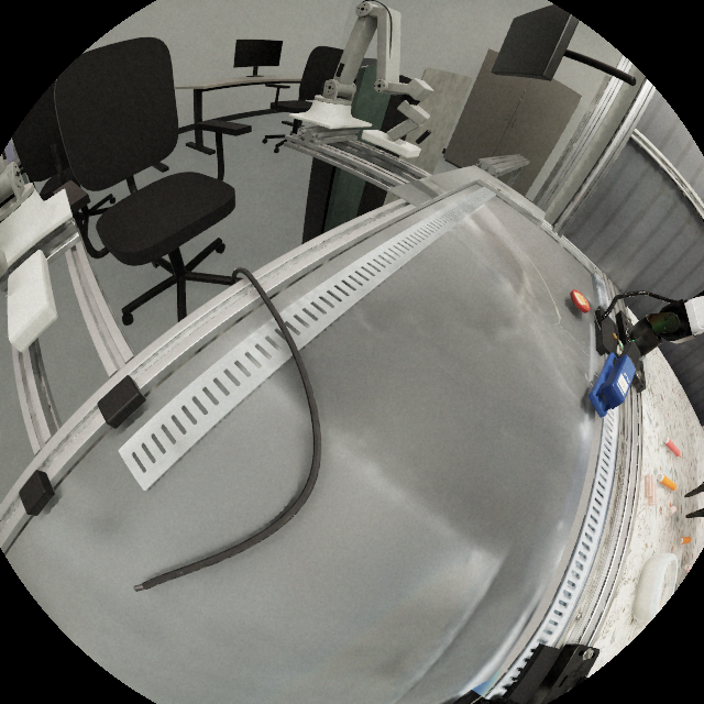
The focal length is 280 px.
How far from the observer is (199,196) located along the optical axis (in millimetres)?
751

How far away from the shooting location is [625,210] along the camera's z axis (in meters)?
0.39

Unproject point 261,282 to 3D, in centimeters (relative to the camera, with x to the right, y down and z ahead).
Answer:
(-8.7, -6.7, 25.2)

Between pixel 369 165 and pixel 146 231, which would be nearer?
pixel 369 165

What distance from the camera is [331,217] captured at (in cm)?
79.4

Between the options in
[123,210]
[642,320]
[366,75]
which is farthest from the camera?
[123,210]

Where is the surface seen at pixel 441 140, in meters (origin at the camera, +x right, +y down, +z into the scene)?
(0.530, -1.253, 1.247)

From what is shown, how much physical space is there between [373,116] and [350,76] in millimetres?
217

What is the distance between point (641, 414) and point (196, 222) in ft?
3.81

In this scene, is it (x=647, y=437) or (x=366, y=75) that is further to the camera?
(x=366, y=75)

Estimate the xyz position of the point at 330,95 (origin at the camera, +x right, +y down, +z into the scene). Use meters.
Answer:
(-0.044, -0.529, 0.397)

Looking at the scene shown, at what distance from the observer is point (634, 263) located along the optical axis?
44.1 centimetres

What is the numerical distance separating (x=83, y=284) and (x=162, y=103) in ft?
3.26

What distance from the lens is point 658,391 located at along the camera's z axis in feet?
1.09

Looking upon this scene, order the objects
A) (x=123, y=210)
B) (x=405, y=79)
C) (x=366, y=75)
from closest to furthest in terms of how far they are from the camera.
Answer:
(x=366, y=75) → (x=405, y=79) → (x=123, y=210)

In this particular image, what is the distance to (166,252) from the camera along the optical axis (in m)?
0.65

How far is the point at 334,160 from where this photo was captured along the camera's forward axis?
479mm

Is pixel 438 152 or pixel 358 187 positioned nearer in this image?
pixel 358 187

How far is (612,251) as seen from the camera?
0.48 metres

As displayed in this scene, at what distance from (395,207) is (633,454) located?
1.705 feet

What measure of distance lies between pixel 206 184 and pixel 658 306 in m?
1.54

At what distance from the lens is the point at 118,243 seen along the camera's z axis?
0.58 metres

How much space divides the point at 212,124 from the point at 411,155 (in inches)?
31.14
